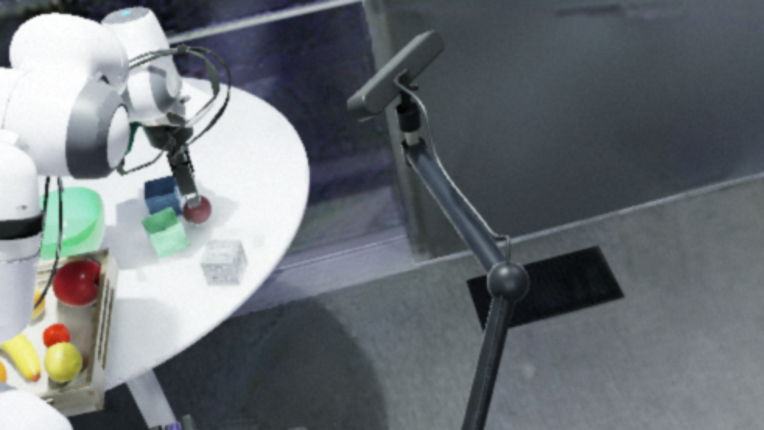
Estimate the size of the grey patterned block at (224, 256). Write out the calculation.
Real span ≈ 7.3 cm
Endpoints: (224, 239), (224, 285)
Span in pixels = 285 - 239 = 46 px
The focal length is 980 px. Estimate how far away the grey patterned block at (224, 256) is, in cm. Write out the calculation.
Distance = focal length * real span / span in pixels = 980 * 7.3 / 46 = 155.5 cm
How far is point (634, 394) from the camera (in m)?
2.662
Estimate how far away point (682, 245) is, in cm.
308.9
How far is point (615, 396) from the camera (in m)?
2.665
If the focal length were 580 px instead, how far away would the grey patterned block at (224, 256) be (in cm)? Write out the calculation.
Distance = focal length * real span / span in pixels = 580 * 7.3 / 46 = 92.0 cm
